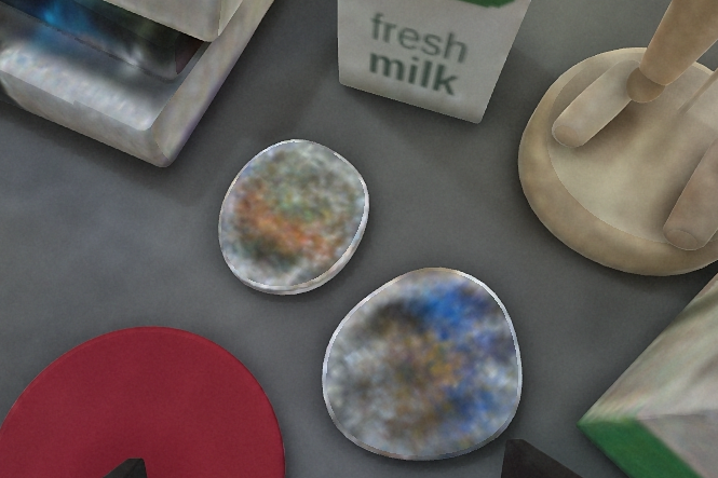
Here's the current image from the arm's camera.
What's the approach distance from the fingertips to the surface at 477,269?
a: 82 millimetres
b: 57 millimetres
a

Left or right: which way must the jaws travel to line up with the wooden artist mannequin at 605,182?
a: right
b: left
a

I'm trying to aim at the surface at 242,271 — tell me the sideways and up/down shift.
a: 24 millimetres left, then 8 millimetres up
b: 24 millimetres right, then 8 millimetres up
a

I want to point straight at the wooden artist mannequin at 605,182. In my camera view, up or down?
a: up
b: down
a

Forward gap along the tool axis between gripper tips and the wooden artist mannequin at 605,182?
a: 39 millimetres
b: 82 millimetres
b

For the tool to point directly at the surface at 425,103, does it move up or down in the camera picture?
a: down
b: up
b

